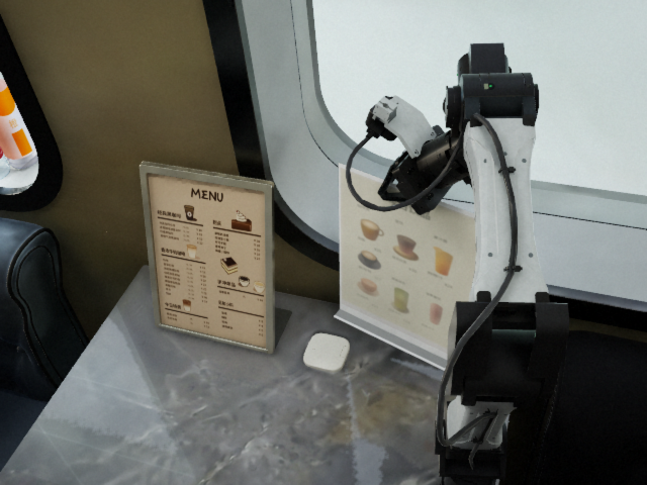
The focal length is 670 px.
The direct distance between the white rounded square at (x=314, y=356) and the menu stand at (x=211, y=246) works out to 0.24m.
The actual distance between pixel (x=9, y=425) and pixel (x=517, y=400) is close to 1.16m.
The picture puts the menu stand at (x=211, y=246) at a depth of 1.06m.
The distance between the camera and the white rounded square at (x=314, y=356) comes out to 1.09m.
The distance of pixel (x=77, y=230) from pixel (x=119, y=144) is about 0.28m.
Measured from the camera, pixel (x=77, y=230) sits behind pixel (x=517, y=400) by 0.65m.
